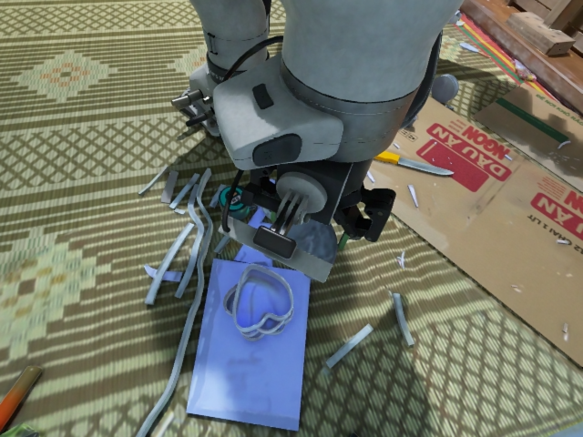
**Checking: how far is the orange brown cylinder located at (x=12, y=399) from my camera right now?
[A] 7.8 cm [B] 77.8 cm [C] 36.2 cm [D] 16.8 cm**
[C] 36.2 cm

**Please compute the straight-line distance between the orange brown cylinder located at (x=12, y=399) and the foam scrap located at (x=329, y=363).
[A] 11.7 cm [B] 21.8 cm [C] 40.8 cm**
[C] 40.8 cm

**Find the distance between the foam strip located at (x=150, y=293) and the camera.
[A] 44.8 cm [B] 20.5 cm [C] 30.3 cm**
[A] 44.8 cm

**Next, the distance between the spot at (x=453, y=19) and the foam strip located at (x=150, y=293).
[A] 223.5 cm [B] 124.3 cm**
[B] 124.3 cm

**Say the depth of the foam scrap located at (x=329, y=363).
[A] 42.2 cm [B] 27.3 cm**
[A] 42.2 cm

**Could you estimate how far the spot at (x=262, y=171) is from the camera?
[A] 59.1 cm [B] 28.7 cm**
[B] 28.7 cm

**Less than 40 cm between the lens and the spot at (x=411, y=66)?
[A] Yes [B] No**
[A] Yes

